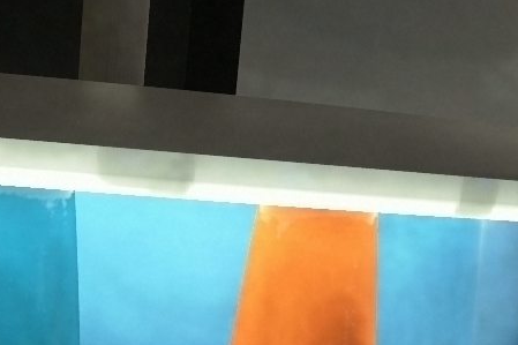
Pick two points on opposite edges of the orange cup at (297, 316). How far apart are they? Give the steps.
Real span ≈ 3.5 cm
Edges: (236, 312), (376, 322)
Span in the image = √((376 − 236)² + (322 − 312)²) = 140 px
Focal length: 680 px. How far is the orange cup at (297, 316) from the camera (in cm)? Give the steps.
Depth = focal length × real span / span in the image = 680 × 3.5 / 140 = 17.0 cm
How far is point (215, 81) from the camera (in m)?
1.600
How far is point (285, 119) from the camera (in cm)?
16.8
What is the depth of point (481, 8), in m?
1.097
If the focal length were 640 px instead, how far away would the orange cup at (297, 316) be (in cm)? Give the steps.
Depth = focal length × real span / span in the image = 640 × 3.5 / 140 = 16.0 cm
